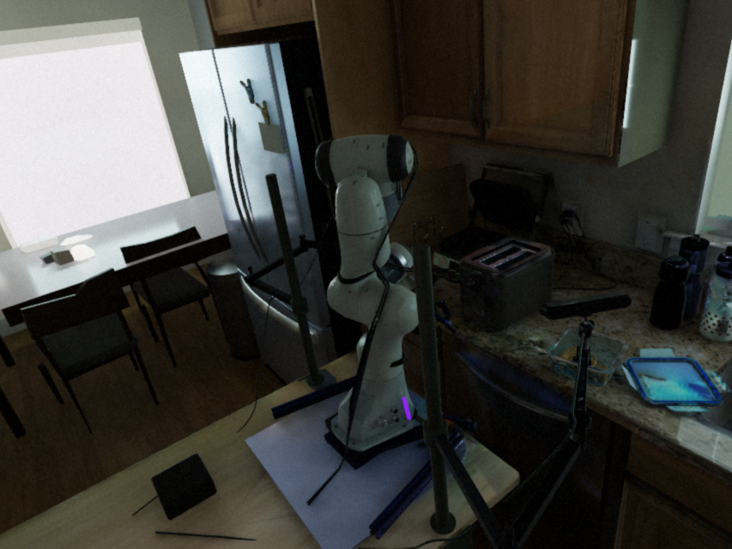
[request] Is the distance from the camera to the dotted white bottle at (724, 328) smaller than the distance from the camera to the open contact grill at (493, 208)?
[reply] yes
[request] Which lies at a shorter distance from the camera: the flat grey-brown rectangle at (268, 135) or the black bottle at (663, 309)?
[reply] the black bottle
[request] Is the spot at (422, 267) located more distant from the camera compared to the spot at (432, 86)?
[reply] no
[request] Check whether the distance from the camera to the spot at (286, 80) is below 3 m.
[reply] yes
